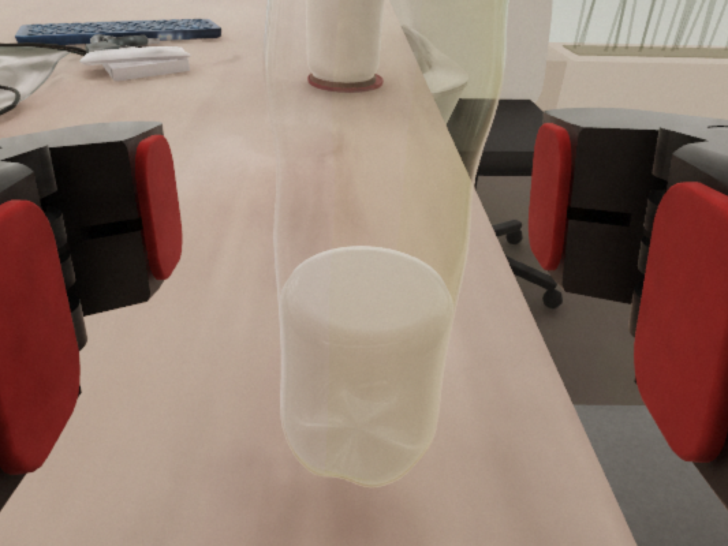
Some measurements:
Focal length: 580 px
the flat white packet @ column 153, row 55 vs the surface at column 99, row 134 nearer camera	the surface at column 99, row 134
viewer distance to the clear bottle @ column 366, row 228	5.8 inches
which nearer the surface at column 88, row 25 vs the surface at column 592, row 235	the surface at column 592, row 235
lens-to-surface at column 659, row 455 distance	26.4 inches
